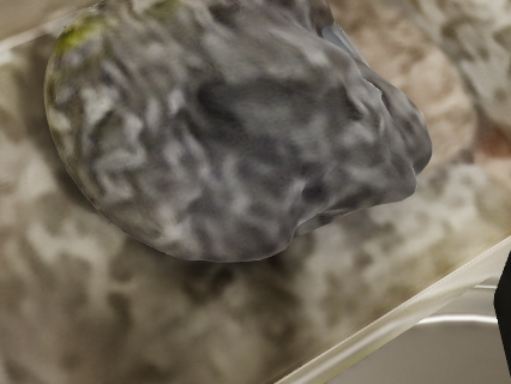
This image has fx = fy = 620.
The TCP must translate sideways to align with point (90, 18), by 3 cm left.
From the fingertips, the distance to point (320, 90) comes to 5 cm.
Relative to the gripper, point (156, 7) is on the left.
